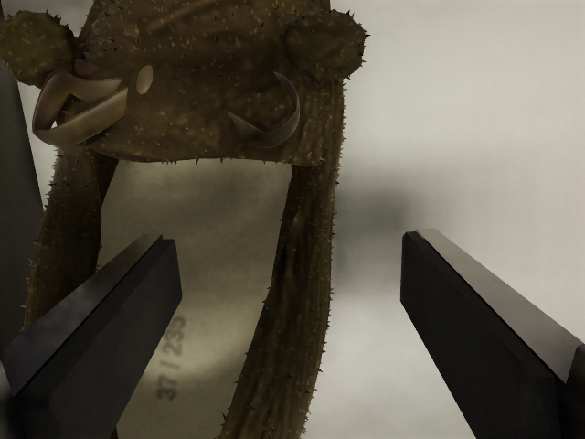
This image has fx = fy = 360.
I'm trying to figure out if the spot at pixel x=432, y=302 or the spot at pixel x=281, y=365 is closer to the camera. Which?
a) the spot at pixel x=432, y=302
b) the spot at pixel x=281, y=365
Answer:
a
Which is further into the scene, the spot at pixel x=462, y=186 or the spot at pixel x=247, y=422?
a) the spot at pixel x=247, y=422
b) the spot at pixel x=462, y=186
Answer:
b
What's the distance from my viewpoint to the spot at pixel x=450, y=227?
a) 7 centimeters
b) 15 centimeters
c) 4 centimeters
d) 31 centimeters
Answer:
b
